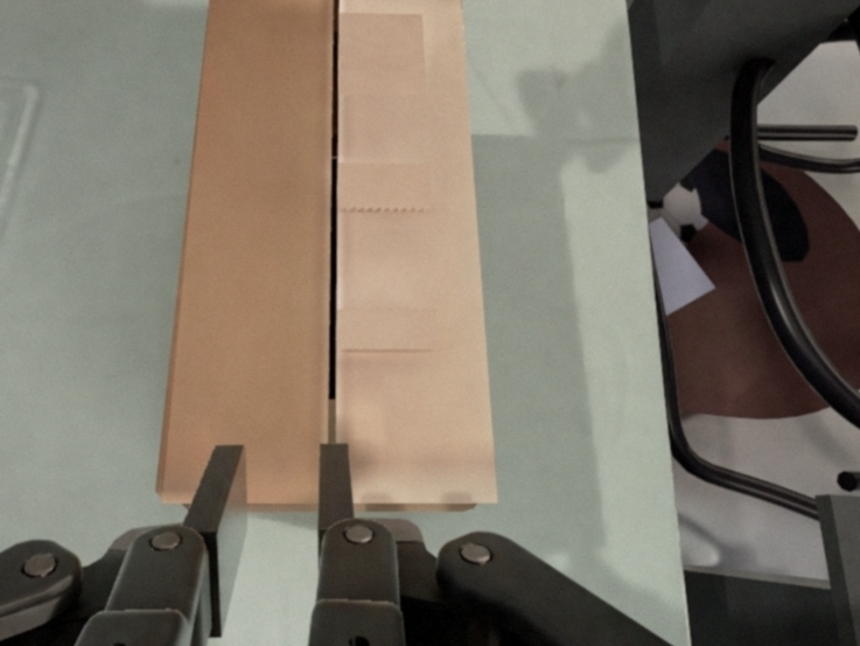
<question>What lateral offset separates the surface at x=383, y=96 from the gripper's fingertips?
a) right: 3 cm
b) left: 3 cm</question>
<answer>a</answer>
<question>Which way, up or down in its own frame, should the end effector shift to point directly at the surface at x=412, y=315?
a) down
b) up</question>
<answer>b</answer>
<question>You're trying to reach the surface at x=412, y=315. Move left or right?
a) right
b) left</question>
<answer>a</answer>
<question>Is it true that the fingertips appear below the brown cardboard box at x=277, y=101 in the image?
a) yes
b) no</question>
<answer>a</answer>
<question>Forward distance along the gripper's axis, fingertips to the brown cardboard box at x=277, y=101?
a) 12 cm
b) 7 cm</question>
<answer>a</answer>
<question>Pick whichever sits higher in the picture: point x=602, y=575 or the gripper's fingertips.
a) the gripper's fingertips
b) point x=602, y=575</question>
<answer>a</answer>
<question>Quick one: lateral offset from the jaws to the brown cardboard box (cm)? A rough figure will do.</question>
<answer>left: 1 cm</answer>
